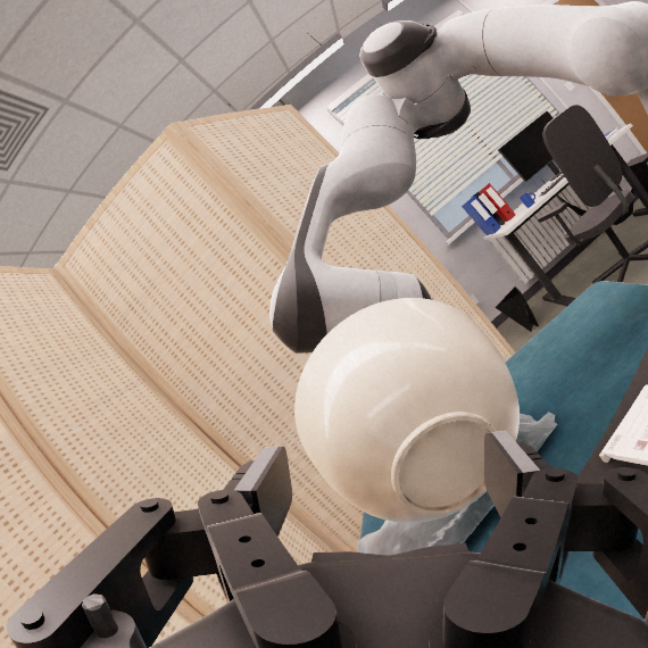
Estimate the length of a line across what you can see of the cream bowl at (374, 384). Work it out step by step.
Physical size: about 10.4 cm
Opposite edges: (346, 318), (470, 504)
Size in pixels = sqrt((470 - 346)^2 + (504 - 318)^2) = 224 px
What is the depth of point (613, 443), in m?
0.378
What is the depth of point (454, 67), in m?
0.539
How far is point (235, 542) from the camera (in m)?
0.073
